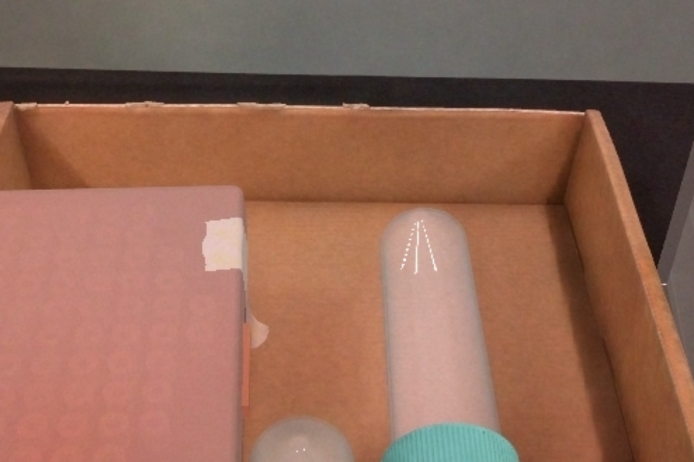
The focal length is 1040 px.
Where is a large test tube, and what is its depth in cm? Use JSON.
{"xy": [447, 351], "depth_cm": 27.4}
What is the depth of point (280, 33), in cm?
74.3
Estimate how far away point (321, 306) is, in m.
0.331
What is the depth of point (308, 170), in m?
0.362
